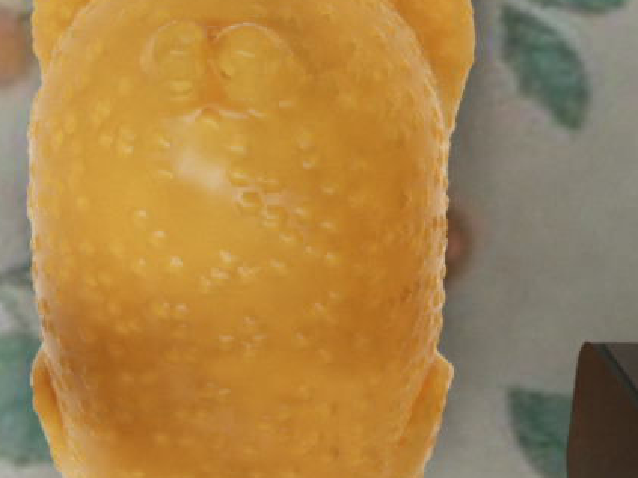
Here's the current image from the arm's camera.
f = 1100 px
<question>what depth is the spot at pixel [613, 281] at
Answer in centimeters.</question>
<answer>21.3 centimeters</answer>
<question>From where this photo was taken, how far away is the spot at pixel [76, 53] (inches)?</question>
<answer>5.8 inches</answer>
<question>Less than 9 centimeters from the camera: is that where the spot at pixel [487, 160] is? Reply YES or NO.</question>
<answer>NO</answer>
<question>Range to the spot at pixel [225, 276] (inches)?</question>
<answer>5.5 inches</answer>
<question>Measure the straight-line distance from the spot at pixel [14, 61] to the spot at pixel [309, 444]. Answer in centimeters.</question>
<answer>8.8 centimeters</answer>
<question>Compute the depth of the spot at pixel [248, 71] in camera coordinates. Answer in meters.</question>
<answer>0.130 meters</answer>
